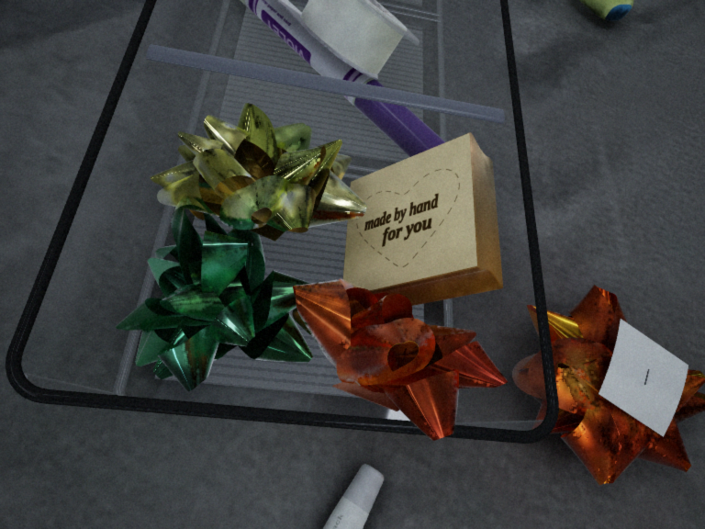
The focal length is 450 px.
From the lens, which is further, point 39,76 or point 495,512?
point 39,76

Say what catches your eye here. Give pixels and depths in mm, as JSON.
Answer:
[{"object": "beige block", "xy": [426, 208], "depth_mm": 148}, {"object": "white tape roll", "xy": [374, 25], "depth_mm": 183}, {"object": "gold gift bow", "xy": [229, 180], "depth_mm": 149}, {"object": "orange gift bow", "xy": [620, 394], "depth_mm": 139}, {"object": "white marker", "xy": [360, 492], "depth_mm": 138}, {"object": "green gift bow", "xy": [179, 328], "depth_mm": 134}]

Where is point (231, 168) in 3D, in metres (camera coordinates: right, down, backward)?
(-0.035, -0.028, -0.129)

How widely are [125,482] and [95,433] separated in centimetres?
1.8

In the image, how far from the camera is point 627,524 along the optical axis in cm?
15.8

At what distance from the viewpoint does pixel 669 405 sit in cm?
14.2

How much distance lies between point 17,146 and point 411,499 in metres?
0.199

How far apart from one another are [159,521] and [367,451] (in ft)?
0.221

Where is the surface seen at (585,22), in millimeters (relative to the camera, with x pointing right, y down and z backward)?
(144, -149, -277)

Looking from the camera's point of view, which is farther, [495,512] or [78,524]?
[495,512]

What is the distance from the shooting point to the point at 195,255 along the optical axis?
14.6 centimetres

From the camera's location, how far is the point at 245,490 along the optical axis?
0.142m

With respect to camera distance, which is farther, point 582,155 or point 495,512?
point 582,155

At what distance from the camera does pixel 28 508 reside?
0.131 metres

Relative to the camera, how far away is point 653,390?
14.2 cm

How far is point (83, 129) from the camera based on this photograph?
0.610 ft

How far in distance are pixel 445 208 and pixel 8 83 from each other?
0.191 meters

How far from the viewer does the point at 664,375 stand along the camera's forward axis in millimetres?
145
